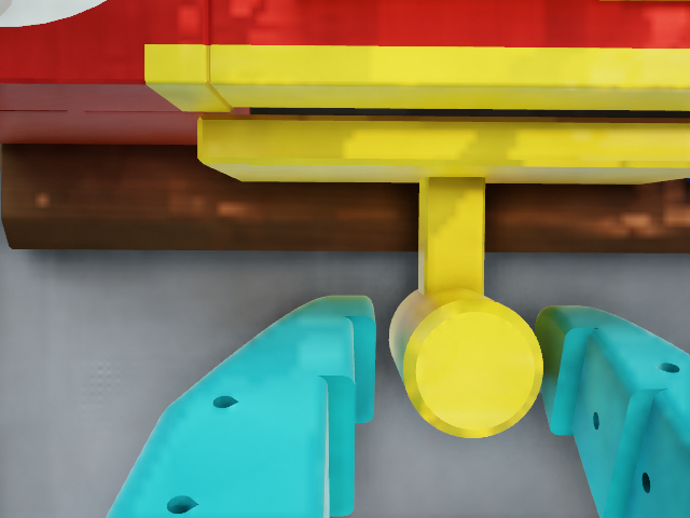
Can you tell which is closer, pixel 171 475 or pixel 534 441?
pixel 171 475

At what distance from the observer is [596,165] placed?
0.061 meters

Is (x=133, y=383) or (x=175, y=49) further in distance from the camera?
(x=133, y=383)

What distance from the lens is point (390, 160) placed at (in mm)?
60

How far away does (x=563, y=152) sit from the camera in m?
0.060

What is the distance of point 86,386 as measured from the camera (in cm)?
9.2

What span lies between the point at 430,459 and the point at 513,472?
0.010 meters

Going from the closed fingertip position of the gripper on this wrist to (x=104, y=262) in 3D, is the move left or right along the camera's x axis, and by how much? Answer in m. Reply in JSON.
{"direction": "left", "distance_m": 0.032}

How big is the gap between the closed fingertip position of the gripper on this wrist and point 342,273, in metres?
0.017

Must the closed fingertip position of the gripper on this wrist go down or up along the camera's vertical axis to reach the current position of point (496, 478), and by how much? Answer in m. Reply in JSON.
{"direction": "down", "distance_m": 0.021}

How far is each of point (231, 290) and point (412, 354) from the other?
0.113 ft

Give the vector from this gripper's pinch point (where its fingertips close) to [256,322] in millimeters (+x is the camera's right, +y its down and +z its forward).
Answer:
(-14, 2, 16)

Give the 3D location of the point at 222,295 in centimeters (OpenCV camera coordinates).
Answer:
(-1.5, 0.4, 9.1)

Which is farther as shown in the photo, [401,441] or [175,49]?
[401,441]

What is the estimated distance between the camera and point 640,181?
0.080 metres

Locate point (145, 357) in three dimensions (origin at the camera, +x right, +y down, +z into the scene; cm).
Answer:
(-2.4, 1.2, 9.2)

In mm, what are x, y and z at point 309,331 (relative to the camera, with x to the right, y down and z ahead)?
(-3, 6, 61)

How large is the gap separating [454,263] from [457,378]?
0.049ft

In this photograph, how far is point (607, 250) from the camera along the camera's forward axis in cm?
8.8

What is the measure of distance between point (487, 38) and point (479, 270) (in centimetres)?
3.1

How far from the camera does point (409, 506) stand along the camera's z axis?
93 millimetres

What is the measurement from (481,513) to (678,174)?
0.158ft

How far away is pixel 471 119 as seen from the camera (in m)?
0.060

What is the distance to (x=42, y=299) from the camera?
9.1 centimetres
